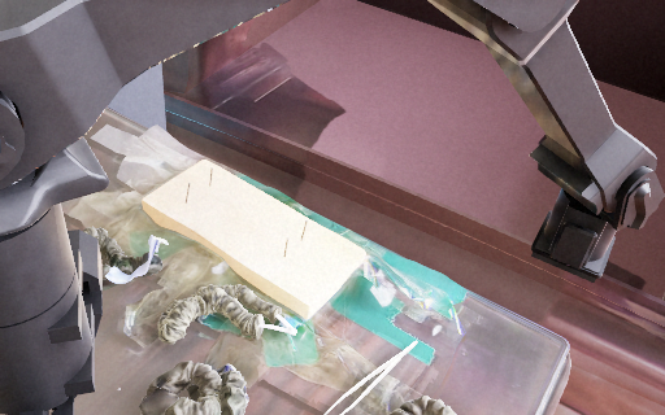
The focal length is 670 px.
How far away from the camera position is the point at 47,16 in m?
0.21

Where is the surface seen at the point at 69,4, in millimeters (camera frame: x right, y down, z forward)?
(-85, -66, 218)

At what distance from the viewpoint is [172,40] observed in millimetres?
248

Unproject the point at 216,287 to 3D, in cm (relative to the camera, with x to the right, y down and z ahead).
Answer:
(-9.1, 6.3, 52.8)

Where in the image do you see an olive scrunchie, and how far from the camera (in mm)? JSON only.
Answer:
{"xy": [201, 304], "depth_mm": 512}

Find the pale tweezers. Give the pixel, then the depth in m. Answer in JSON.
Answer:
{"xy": [403, 353], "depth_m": 0.505}

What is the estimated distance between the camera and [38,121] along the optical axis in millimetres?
226

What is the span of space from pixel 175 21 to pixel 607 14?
1.18m

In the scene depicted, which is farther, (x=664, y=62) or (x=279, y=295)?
(x=664, y=62)

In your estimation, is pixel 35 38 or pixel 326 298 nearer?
pixel 35 38

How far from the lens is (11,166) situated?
223 millimetres

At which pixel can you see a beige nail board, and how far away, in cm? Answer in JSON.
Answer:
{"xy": [260, 253], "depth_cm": 55.0}

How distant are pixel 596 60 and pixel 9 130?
49.78 inches

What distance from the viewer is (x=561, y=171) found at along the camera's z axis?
51.8 cm

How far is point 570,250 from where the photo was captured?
58.6cm

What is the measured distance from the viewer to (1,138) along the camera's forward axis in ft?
0.70

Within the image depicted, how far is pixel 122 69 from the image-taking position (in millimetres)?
244

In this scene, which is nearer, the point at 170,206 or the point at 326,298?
the point at 326,298

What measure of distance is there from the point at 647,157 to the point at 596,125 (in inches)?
2.89

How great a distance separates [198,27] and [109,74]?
1.45 inches
